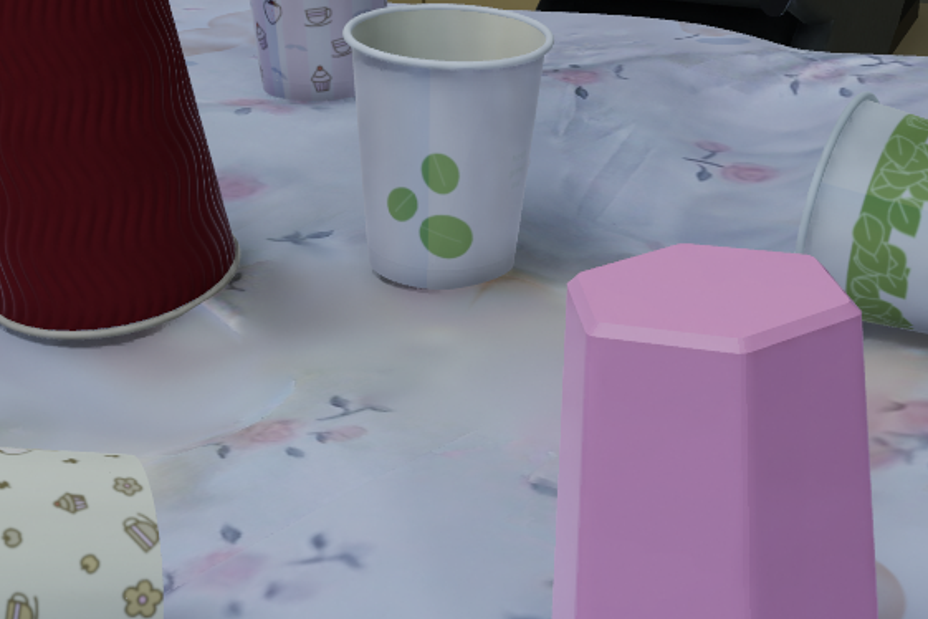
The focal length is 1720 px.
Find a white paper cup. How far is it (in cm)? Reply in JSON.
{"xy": [420, 90], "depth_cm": 53.8}
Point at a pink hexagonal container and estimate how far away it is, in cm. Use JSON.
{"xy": [751, 543], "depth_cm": 29.7}
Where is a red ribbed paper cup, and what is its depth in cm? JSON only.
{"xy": [124, 224], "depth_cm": 54.0}
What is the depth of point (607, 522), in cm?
30.8
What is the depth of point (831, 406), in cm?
30.1
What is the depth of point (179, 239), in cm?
55.3
